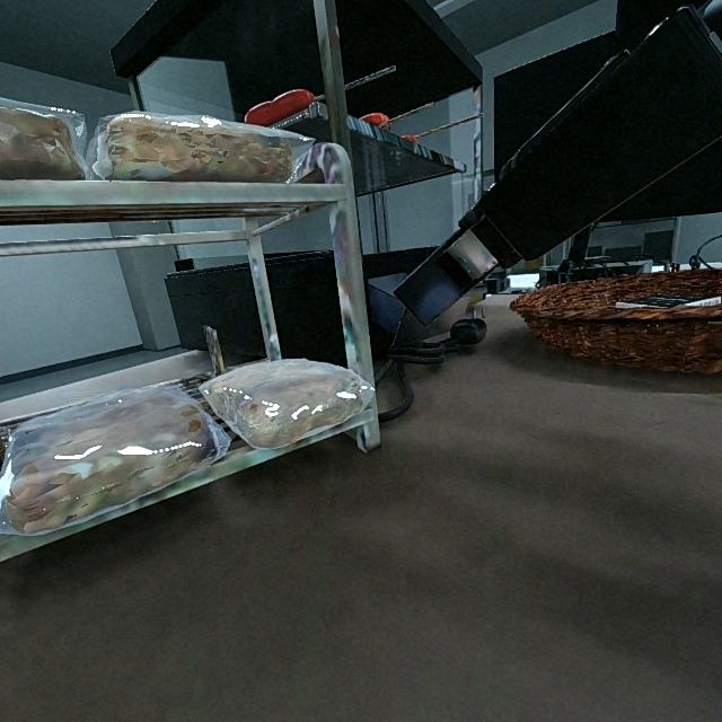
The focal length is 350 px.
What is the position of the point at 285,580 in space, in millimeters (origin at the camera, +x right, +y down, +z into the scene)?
(-30, 87, 141)

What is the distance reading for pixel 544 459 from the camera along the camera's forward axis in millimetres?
199

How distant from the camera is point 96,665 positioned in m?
0.117

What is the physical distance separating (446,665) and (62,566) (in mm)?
170

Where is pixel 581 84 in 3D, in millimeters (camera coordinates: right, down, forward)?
(502, -630, 805)

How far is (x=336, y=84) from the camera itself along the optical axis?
326 millimetres

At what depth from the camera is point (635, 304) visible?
1.209 feet

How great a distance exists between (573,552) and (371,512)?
0.085 metres

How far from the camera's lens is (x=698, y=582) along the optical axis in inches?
4.78

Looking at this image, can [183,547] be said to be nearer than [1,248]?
Yes

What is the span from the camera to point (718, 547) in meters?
0.134

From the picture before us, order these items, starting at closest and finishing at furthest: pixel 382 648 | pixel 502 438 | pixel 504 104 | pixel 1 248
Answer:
1. pixel 382 648
2. pixel 502 438
3. pixel 1 248
4. pixel 504 104

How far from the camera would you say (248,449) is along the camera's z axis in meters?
0.183

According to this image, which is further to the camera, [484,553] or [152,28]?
[152,28]

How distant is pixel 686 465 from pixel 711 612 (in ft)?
0.305

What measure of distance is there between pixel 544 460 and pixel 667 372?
191 mm

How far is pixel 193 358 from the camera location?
561mm
